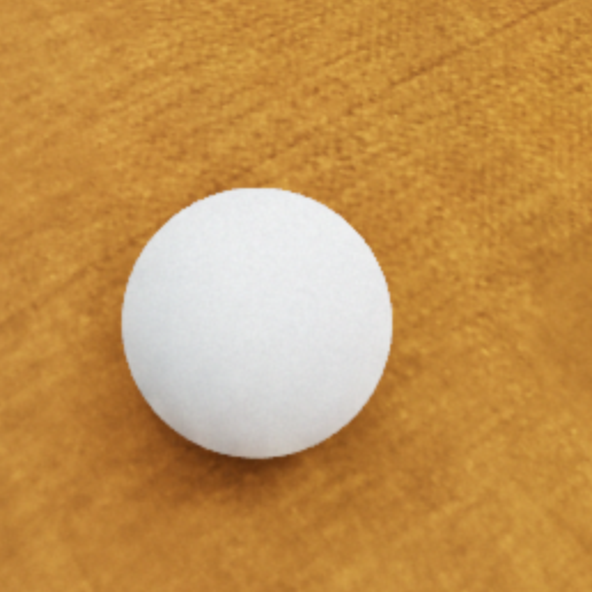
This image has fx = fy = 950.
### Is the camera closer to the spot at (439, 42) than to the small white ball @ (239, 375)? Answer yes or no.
No.

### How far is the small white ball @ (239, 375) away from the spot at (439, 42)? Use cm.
Approx. 9.9 centimeters.

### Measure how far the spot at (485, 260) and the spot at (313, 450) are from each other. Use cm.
Approx. 4.5 centimeters.

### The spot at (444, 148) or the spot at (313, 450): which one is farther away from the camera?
The spot at (444, 148).

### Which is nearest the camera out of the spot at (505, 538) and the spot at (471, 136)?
The spot at (505, 538).

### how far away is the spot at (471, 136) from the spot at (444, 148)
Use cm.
Approx. 0.6 centimeters.

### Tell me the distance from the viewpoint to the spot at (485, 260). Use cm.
Approx. 16.1 centimeters.

